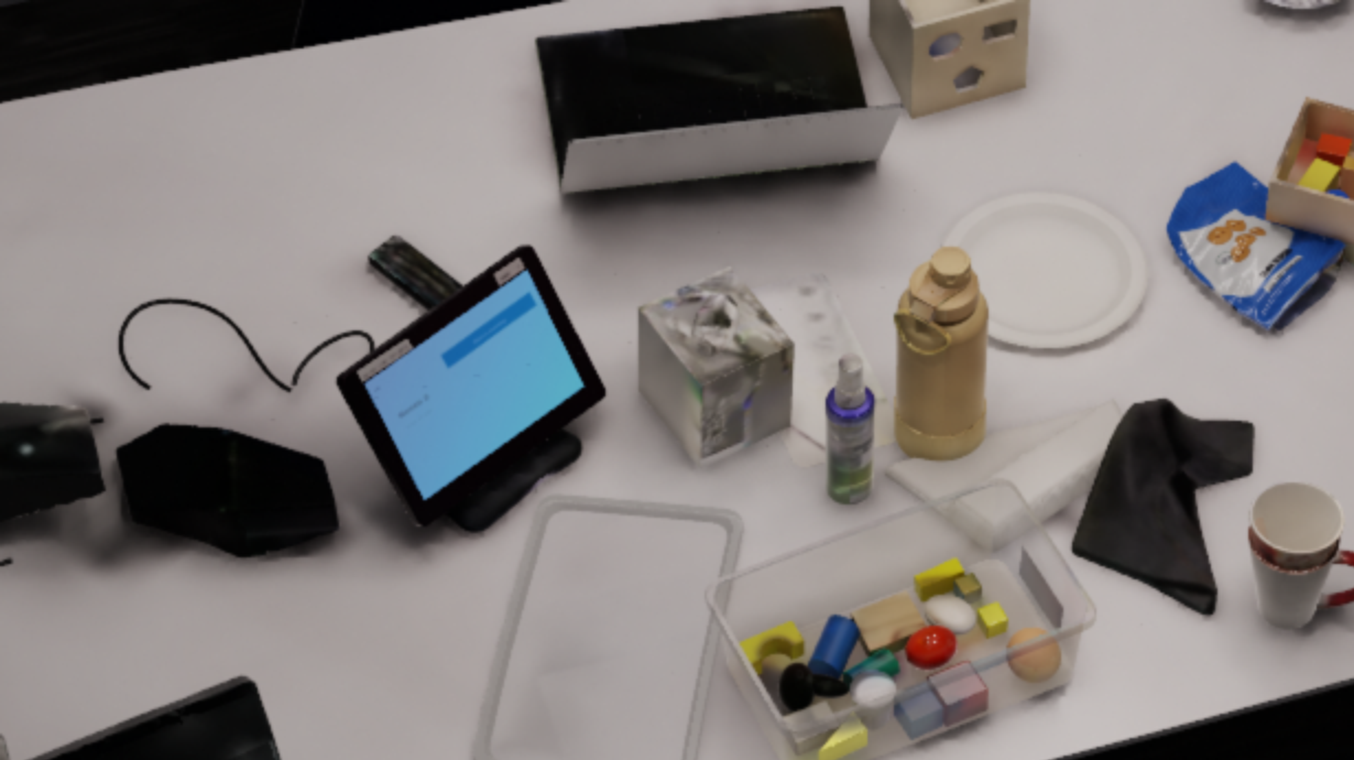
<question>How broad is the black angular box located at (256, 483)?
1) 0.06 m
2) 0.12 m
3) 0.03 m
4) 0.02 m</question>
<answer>2</answer>
